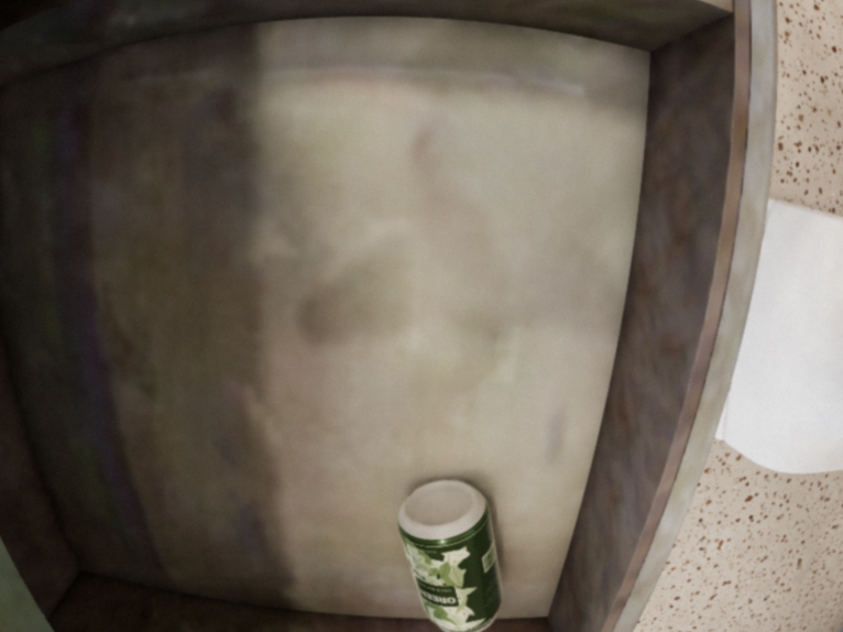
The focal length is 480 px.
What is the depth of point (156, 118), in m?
0.248
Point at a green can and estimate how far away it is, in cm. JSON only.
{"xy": [446, 578], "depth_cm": 31.3}
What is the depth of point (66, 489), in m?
0.361
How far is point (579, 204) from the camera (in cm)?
28.2
